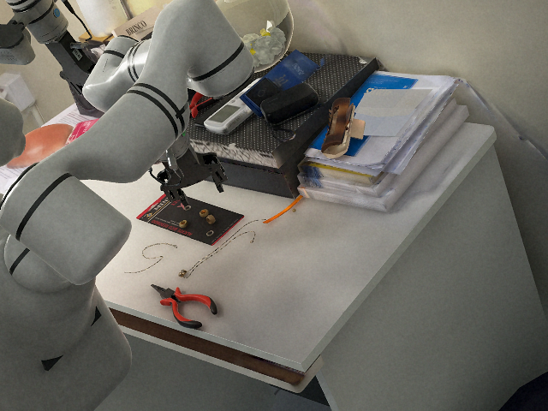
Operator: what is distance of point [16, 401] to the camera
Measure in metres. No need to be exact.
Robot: ~1.3 meters
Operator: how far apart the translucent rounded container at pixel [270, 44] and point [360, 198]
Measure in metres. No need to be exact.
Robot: ~0.3 meters
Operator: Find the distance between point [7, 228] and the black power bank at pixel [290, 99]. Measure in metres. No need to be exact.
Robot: ~0.8 meters
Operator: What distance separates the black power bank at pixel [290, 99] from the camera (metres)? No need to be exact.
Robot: ~1.8 meters
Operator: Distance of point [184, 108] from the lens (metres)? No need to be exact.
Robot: ~1.2 meters
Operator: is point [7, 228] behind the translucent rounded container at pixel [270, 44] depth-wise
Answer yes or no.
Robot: no
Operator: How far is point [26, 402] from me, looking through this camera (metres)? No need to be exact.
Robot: ~1.3 meters
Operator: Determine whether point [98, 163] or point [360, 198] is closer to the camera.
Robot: point [98, 163]
